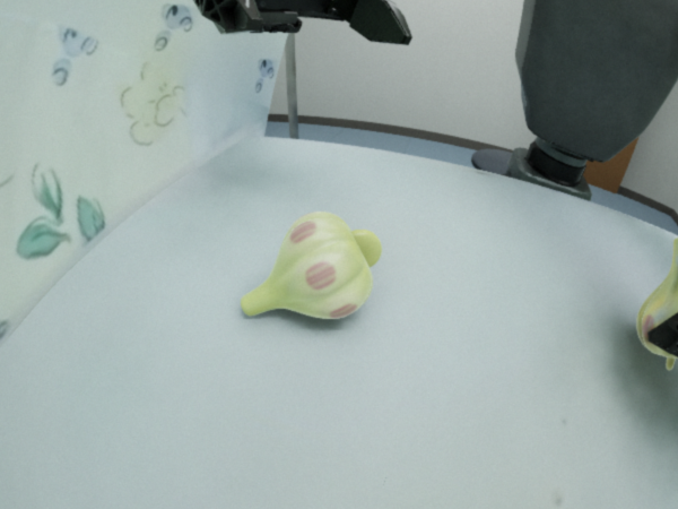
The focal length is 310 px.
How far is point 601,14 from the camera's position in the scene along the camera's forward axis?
0.150m

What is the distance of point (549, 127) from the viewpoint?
293 millimetres

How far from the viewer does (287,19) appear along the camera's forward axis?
6.43 inches

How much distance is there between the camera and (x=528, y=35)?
237 mm

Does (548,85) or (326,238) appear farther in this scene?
(548,85)

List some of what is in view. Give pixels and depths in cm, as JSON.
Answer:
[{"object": "yellow-green garlic bulb", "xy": [318, 247], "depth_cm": 14.7}]

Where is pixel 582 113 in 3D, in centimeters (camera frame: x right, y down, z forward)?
(27.5, -16.1, 25.1)

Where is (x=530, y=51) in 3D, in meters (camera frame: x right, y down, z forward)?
(0.206, -0.222, 0.243)

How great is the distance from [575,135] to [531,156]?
0.316ft

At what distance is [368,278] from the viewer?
0.159 meters

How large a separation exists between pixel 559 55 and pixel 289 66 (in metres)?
0.518

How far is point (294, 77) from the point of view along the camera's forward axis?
58.7 cm

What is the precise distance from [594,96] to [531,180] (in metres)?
0.154

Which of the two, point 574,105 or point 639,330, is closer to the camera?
point 639,330

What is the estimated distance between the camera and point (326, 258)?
0.470 ft

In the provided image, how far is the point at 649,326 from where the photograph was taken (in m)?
0.120

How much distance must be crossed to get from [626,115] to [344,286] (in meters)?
0.373

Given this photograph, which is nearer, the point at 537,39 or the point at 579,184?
the point at 537,39
